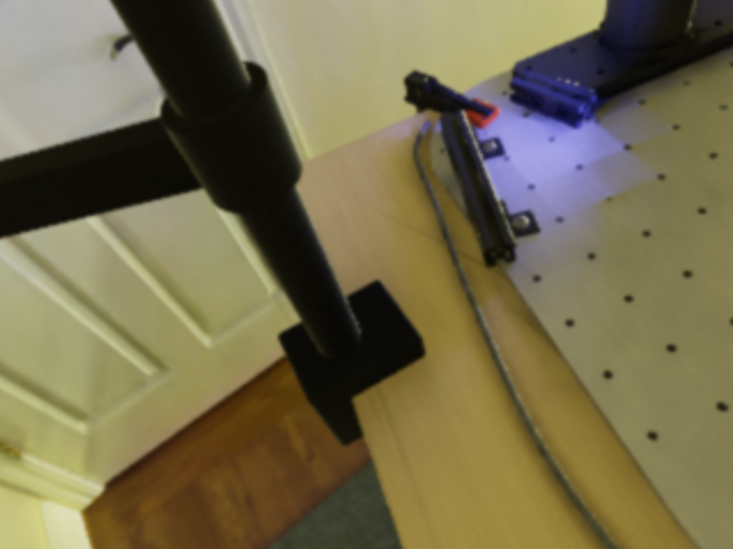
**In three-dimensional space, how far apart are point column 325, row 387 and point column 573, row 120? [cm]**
About 28.4 cm

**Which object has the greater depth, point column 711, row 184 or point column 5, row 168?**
Point column 711, row 184

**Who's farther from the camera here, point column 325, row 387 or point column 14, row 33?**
Point column 14, row 33

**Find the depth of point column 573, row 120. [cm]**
About 40.4 cm

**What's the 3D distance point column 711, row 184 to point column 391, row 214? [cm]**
About 21.9 cm

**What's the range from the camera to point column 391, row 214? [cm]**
About 40.5 cm

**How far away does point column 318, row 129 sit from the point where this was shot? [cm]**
About 107.6 cm

